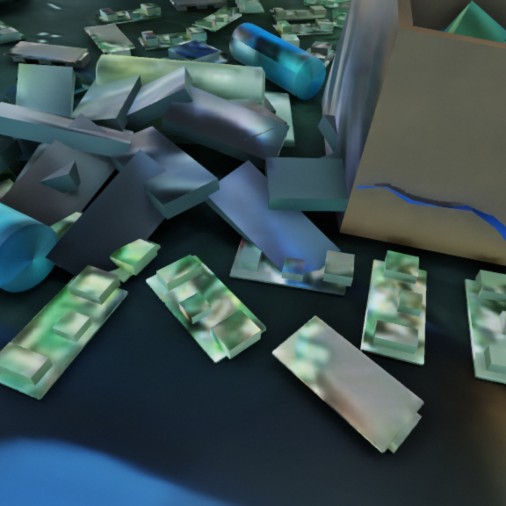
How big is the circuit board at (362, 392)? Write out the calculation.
Real span ≈ 3.2 cm
Edges: (295, 332), (409, 433)
Span in pixels = √((409 − 295)² + (433 − 332)²) = 152 px
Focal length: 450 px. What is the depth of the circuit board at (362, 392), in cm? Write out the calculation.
Depth = focal length × real span / span in pixels = 450 × 3.2 / 152 = 9.5 cm
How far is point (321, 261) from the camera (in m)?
0.125
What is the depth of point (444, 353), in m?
0.110
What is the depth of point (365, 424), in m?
0.091
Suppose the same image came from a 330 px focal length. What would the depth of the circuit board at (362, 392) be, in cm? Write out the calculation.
Depth = focal length × real span / span in pixels = 330 × 3.2 / 152 = 6.9 cm
